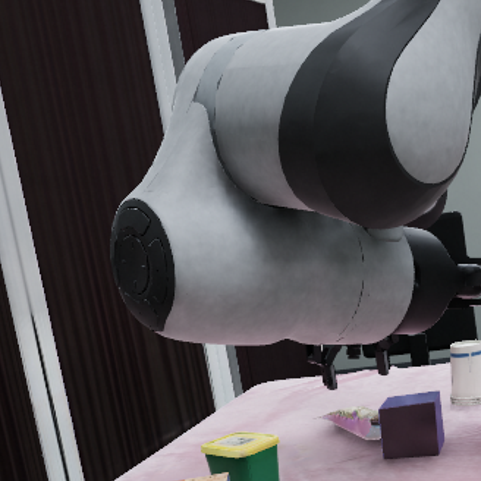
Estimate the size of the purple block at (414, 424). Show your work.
Physical size ~ 8.3 cm
Edges: (379, 428), (442, 422)
Size in the image = sqrt((442 - 379)**2 + (428 - 422)**2) = 63 px
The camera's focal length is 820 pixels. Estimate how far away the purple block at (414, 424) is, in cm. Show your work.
Depth = focal length * physical size / size in the image = 820 * 8.3 / 63 = 108.0 cm
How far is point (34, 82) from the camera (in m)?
1.538
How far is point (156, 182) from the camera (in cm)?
43.1
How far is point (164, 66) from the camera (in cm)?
186.5
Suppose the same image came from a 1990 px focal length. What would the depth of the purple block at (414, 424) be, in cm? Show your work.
Depth = focal length * physical size / size in the image = 1990 * 8.3 / 63 = 262.2 cm
